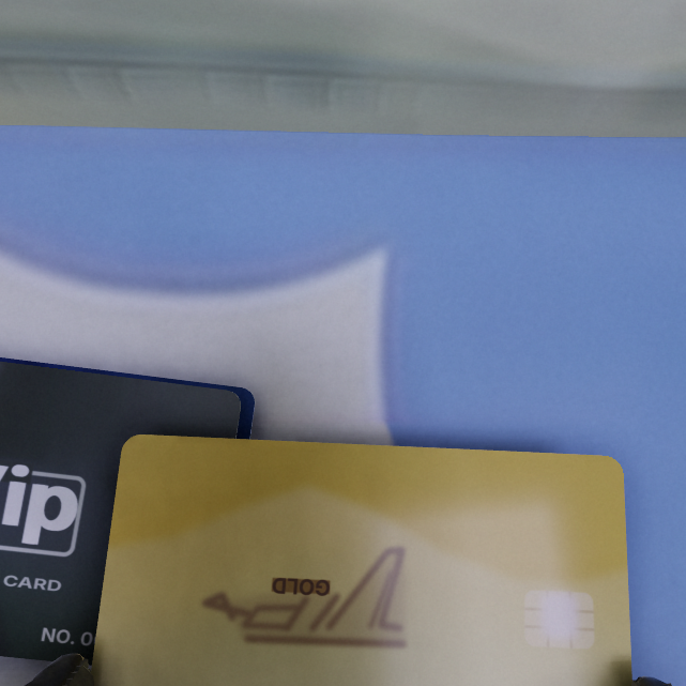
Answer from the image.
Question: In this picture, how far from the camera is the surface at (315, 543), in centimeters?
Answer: 9.8 cm, roughly.

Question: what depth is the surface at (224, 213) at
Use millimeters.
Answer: I'd estimate 130 mm.

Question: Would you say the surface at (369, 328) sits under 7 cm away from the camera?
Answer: No.

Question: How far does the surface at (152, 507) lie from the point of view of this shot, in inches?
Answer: Approximately 4.0 in.

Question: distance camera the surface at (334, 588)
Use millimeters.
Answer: About 96 mm from the camera.

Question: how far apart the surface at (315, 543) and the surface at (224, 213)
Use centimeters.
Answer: Best guess: 7.2 cm.

